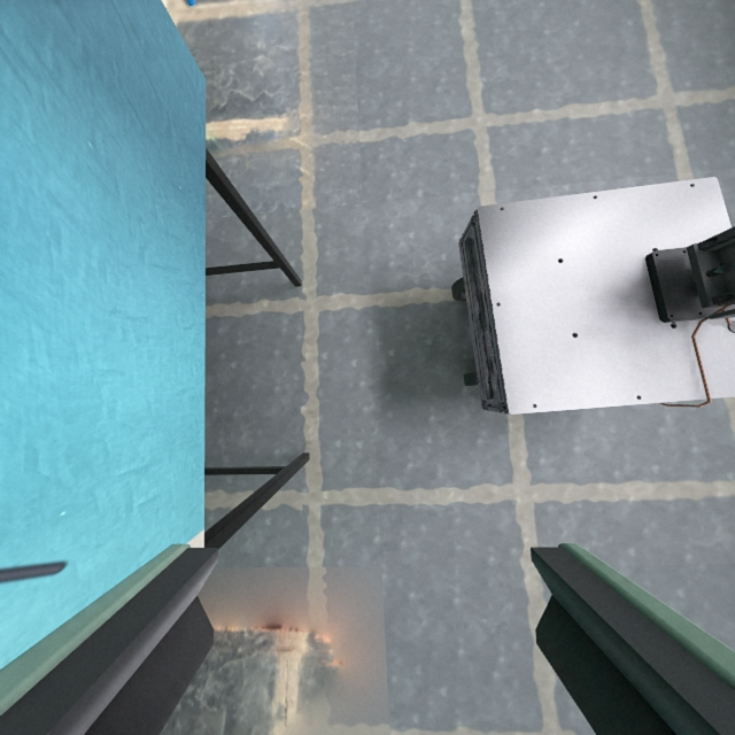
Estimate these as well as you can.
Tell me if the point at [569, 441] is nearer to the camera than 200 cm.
Yep.
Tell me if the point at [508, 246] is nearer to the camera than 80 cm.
Yep.
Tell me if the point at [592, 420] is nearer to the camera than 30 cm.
Nope.
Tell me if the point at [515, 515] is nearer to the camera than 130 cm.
Yep.
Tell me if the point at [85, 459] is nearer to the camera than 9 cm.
Nope.
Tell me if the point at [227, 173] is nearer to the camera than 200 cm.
Yep.
